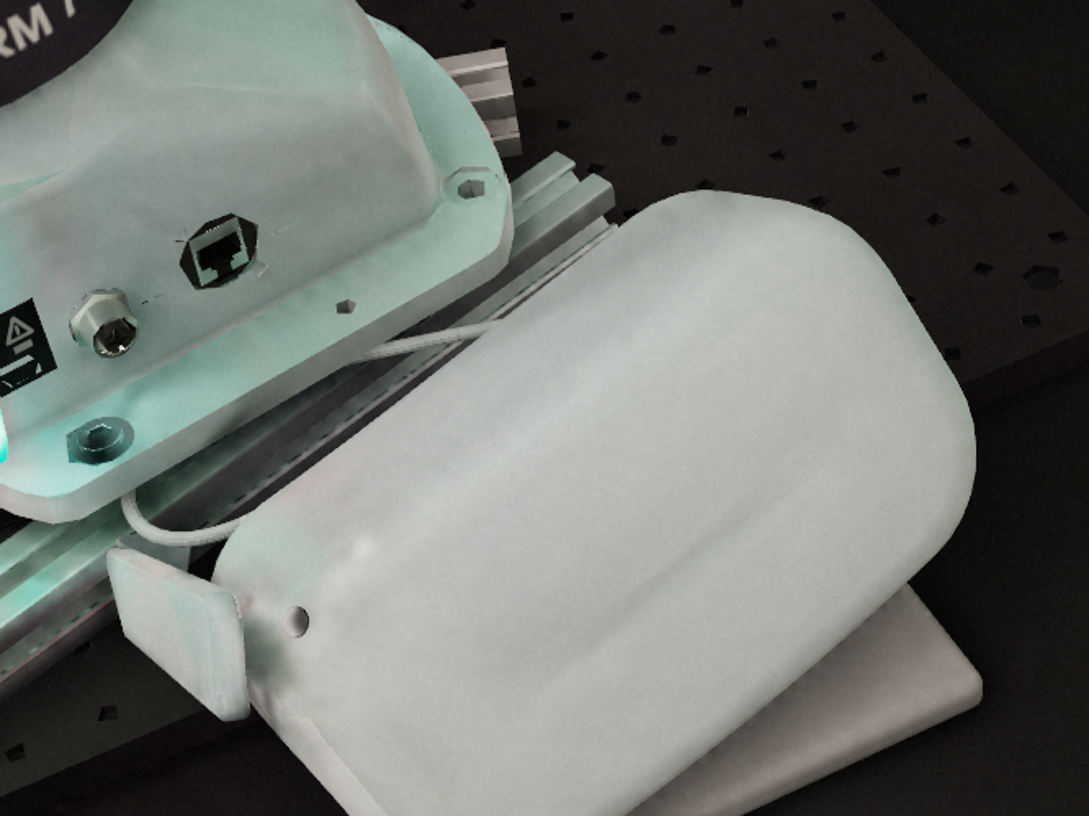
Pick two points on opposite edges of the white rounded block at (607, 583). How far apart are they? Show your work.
True span: about 17.9 cm
Edges: (310, 770), (949, 370)
Apparent span = sqrt((949 - 310)^2 + (770 - 370)^2) = 754 px
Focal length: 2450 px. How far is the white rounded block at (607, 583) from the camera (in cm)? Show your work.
Distance from the camera = focal length * true span / apparent span = 2450 * 17.9 / 754 = 58.2 cm
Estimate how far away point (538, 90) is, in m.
0.80
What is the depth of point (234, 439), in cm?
67.0
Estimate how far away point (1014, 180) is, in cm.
73.8
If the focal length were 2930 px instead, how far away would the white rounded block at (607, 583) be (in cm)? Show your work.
Distance from the camera = focal length * true span / apparent span = 2930 * 17.9 / 754 = 69.6 cm
